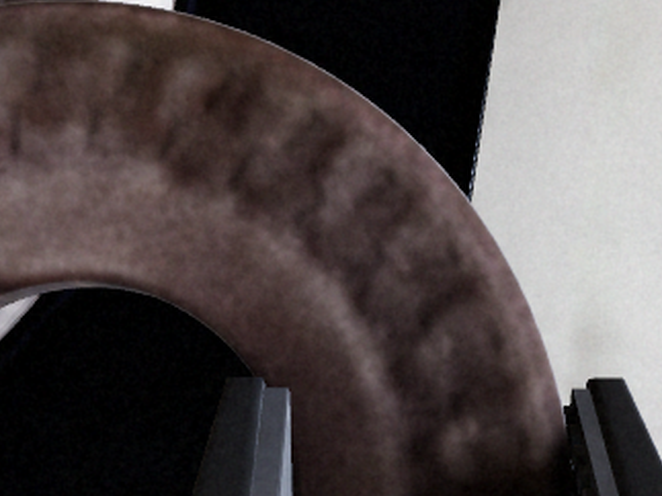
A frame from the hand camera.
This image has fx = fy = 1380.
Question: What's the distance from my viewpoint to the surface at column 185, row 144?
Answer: 169 mm

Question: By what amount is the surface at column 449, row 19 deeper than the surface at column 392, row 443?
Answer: 79 mm

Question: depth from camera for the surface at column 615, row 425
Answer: 154 mm

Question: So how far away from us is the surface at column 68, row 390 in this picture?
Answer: 235 mm

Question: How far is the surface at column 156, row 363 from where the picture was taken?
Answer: 236 mm

